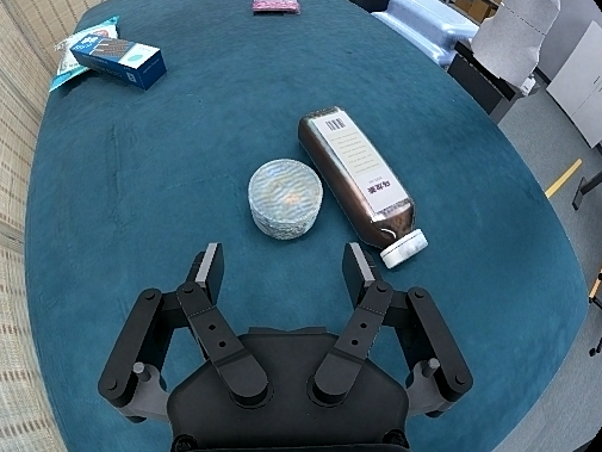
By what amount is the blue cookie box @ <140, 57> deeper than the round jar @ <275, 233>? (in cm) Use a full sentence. The extra depth of the blue cookie box @ <140, 57> over the round jar @ <275, 233> is 4.6 cm.
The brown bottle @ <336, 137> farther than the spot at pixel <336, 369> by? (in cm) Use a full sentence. The extra depth of the brown bottle @ <336, 137> over the spot at pixel <336, 369> is 15.7 cm.
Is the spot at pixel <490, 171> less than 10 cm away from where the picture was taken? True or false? False.
